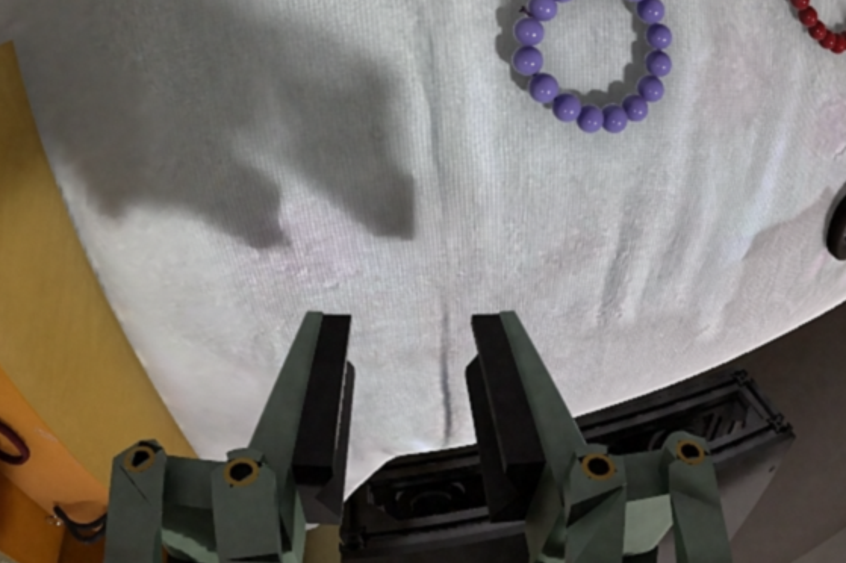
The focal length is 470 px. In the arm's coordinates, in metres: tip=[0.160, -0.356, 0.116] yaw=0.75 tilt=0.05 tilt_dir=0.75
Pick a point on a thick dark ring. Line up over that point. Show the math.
Thick dark ring: pixel (839, 244)
Where the gripper would land: (399, 267)
Gap right in the picture ≈ 0.227 m
Gap up in the picture ≈ 0.012 m
Picture right, in the arm's axes = (cos(yaw), sin(yaw)) = (cos(0.75), sin(0.75)) = (0.732, 0.682)
Picture up, in the arm's axes = (-sin(yaw), cos(yaw)) = (-0.682, 0.732)
Move = gap right × picture right + gap up × picture up = 0.227 × (0.732, 0.682) + 0.012 × (-0.682, 0.732) = (0.158, 0.164) m
Target = tip + move = (0.160, -0.356) + (0.158, 0.164) = (0.318, -0.192) m
Length of the move = √(0.158² + 0.164²) = 0.228 m
Lined up already (within 0.02 m)? 0.228 ≥ 0.02, so no
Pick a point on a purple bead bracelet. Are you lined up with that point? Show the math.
Purple bead bracelet: pixel (656, 35)
Where the gripper would land: (399, 267)
Gap right in the picture ≈ 0.081 m
Gap up in the picture ≈ 0.087 m
Picture right, in the arm's axes = (cos(yaw), sin(yaw)) = (cos(0.75), sin(0.75)) = (0.732, 0.682)
Picture up, in the arm's axes = (-sin(yaw), cos(yaw)) = (-0.682, 0.732)
Move = gap right × picture right + gap up × picture up = 0.081 × (0.732, 0.682) + 0.087 × (-0.682, 0.732) = (0.000, 0.119) m
Target = tip + move = (0.160, -0.356) + (0.000, 0.119) = (0.160, -0.237) m
Length of the move = √(0.000² + 0.119²) = 0.119 m
Lined up (within 0.02 m)? 0.119 ≥ 0.02, so no
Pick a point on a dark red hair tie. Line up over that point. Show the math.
Dark red hair tie: pixel (21, 459)
Where the gripper would land: (399, 267)
Gap right in the picture ≈ -0.244 m
Gap up in the picture ≈ -0.135 m
Picture right, in the arm's axes = (cos(yaw), sin(yaw)) = (cos(0.75), sin(0.75)) = (0.732, 0.682)
Picture up, in the arm's axes = (-sin(yaw), cos(yaw)) = (-0.682, 0.732)
Move = gap right × picture right + gap up × picture up = -0.244 × (0.732, 0.682) + (-0.135) × (-0.682, 0.732) = (-0.087, -0.265) m
Target = tip + move = (0.160, -0.356) + (-0.087, -0.265) = (0.073, -0.621) m
Length of the move = √((-0.087)² + (-0.265)²) = 0.279 m
Lined up already (within 0.02 m)? 0.279 ≥ 0.02, so no
